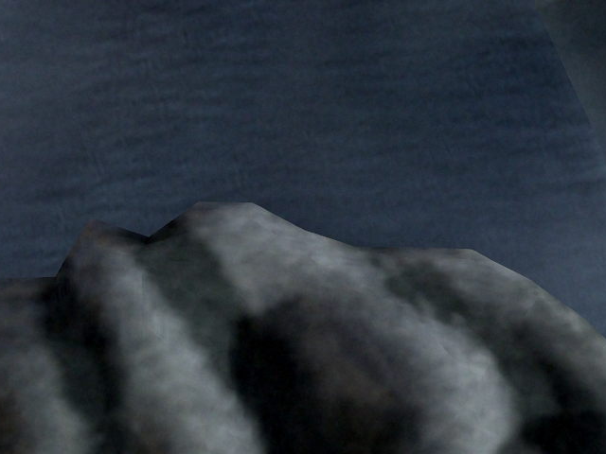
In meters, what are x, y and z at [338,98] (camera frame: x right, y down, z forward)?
(0.006, -0.023, 0.154)

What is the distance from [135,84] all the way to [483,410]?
98mm

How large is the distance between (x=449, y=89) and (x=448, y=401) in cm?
9.0

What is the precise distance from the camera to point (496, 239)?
0.492 ft

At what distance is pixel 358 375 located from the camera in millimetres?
80

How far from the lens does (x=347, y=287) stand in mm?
85

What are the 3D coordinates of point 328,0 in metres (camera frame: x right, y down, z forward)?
(0.005, -0.041, 0.158)

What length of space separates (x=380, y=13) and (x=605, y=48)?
46.9 cm

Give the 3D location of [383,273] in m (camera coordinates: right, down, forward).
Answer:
(0.008, 0.005, 0.090)

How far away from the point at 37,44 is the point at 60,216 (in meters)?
0.03

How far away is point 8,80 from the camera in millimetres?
152

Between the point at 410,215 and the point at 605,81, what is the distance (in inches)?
18.56

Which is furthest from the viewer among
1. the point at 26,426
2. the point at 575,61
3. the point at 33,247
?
the point at 575,61

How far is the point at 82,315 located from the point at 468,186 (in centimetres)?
8.8

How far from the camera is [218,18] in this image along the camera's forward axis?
0.16m

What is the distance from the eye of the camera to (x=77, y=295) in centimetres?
8.3

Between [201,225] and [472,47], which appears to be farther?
[472,47]

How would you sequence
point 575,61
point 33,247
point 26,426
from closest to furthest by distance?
point 26,426
point 33,247
point 575,61

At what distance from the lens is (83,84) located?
0.15 m

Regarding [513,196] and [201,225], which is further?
[513,196]

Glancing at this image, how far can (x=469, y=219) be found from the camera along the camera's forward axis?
0.494ft

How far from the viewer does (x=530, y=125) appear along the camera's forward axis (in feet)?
0.51

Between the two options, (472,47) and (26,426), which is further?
(472,47)
